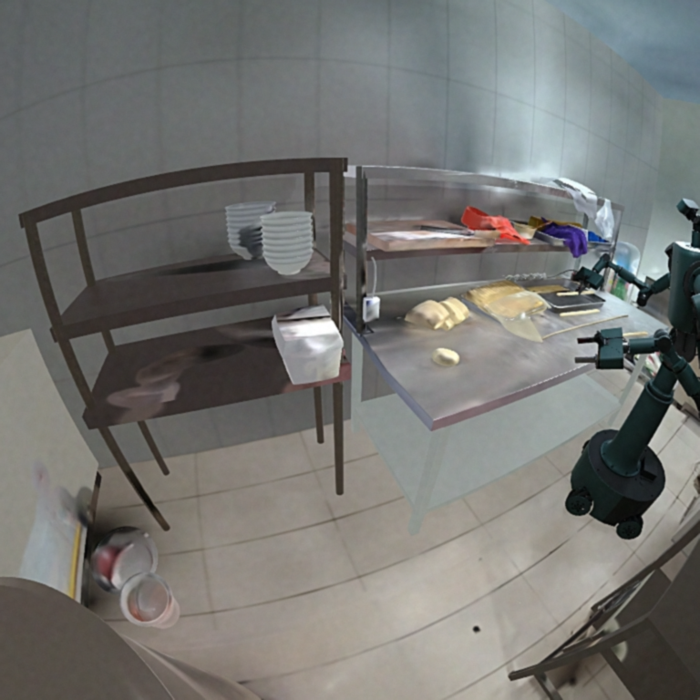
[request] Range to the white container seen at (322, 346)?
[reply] ~94.9 cm.
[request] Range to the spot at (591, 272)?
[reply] ~145.0 cm.
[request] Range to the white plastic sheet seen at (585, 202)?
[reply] ~129.8 cm.
